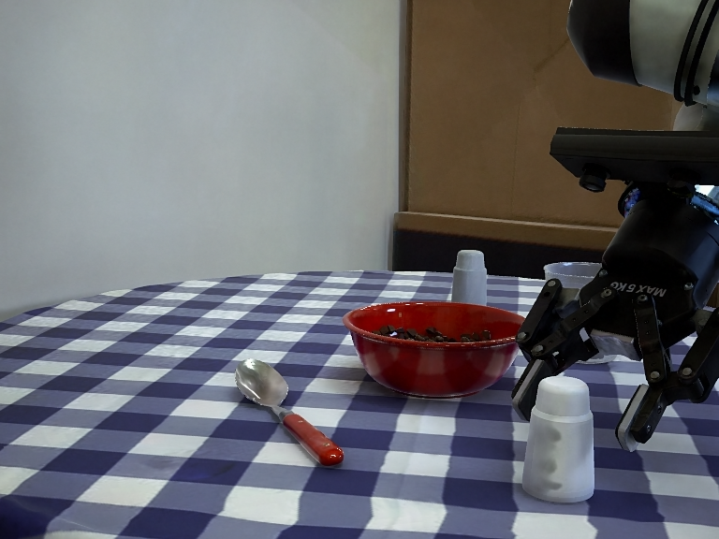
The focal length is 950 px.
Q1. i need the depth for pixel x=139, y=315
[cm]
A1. 106.4

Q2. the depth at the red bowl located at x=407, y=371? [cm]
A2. 76.1

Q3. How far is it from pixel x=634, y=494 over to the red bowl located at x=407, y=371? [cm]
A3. 21.8

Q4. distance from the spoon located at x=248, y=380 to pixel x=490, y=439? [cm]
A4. 20.9

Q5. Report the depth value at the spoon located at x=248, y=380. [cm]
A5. 78.3

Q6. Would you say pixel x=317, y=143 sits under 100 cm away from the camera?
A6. nope

